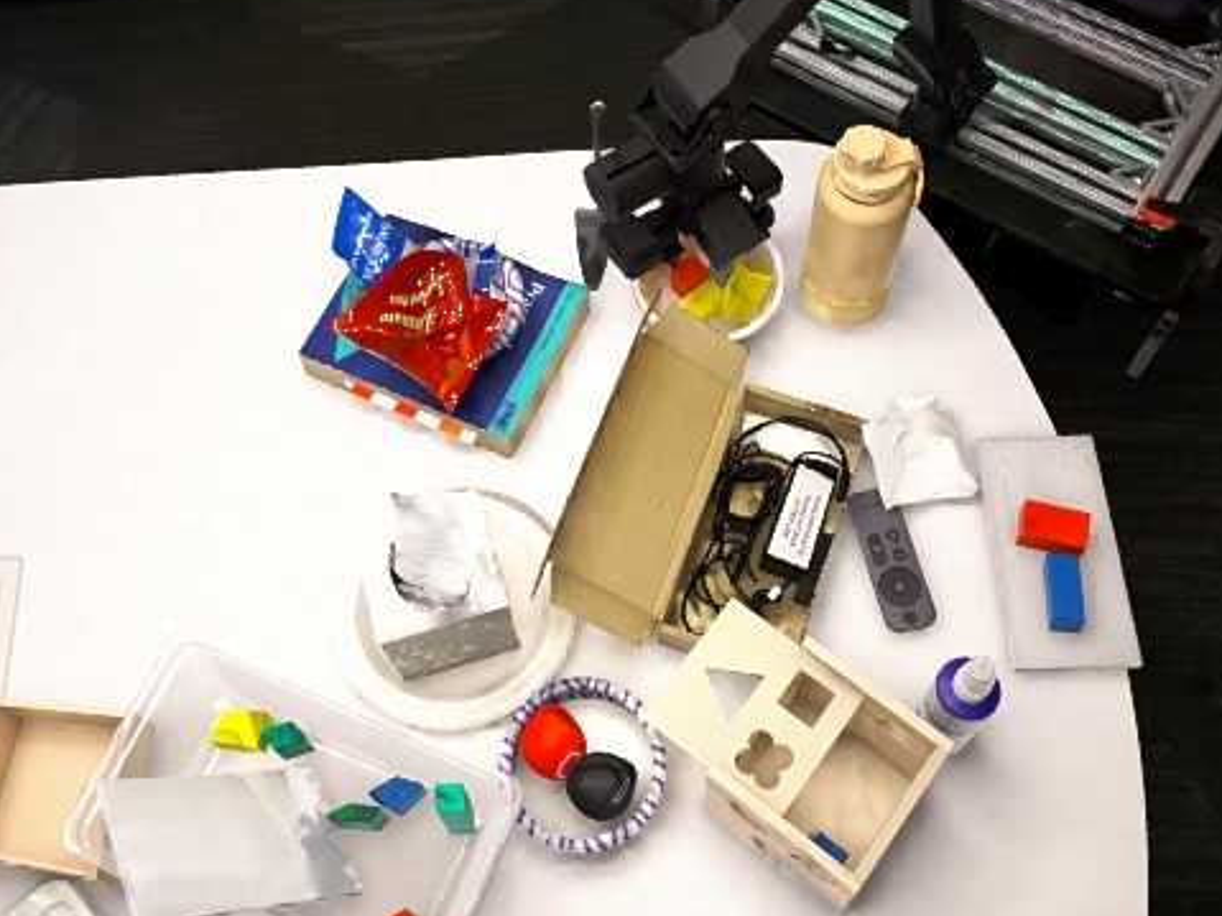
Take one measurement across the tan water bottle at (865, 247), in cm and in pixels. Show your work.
Actual size ≈ 9.0 cm
Opposite edges: (808, 233), (897, 256)
Size in pixels = √((897 − 808)² + (256 − 233)²) = 92 px
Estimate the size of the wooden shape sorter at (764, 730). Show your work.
Actual size ≈ 20.8 cm
Opposite edges: (678, 666), (897, 830)
Size in pixels = √((897 − 678)² + (830 − 666)²) = 274 px
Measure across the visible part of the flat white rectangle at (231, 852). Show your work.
Actual size ≈ 11.6 cm
Opposite edges: (219, 773), (241, 912)
Size in pixels = √((241 − 219)² + (912 − 773)²) = 141 px
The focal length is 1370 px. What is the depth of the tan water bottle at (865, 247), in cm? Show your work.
Distance from the camera = focal length × actual size / size in pixels = 1370 × 9.0 / 92 = 134.0 cm
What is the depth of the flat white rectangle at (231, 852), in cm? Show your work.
Distance from the camera = focal length × actual size / size in pixels = 1370 × 11.6 / 141 = 112.7 cm
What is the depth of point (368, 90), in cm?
259.8
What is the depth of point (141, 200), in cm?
154.2
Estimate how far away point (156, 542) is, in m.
1.340
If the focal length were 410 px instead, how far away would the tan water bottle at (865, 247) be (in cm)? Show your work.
Distance from the camera = focal length × actual size / size in pixels = 410 × 9.0 / 92 = 40.1 cm
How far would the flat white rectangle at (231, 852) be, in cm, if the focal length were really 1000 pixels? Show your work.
Distance from the camera = focal length × actual size / size in pixels = 1000 × 11.6 / 141 = 82.3 cm
